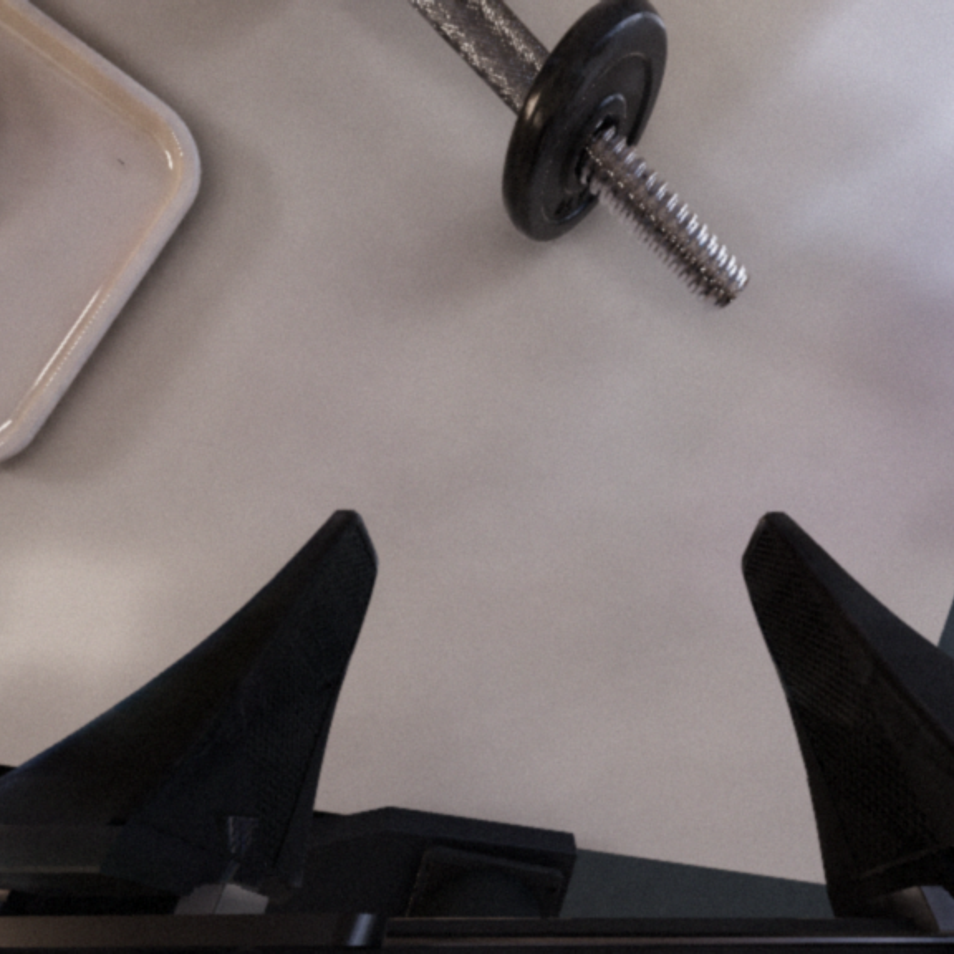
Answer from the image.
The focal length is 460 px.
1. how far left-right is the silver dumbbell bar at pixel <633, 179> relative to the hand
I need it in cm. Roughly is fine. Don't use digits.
Right by three centimetres
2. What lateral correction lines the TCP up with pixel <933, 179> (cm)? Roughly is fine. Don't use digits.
Right by twenty-three centimetres
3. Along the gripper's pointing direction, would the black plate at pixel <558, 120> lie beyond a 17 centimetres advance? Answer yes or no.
No
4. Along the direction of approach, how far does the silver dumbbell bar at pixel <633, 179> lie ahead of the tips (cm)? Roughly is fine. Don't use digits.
Fifteen centimetres
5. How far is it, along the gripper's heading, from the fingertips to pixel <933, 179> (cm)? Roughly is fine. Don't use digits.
Twenty-four centimetres
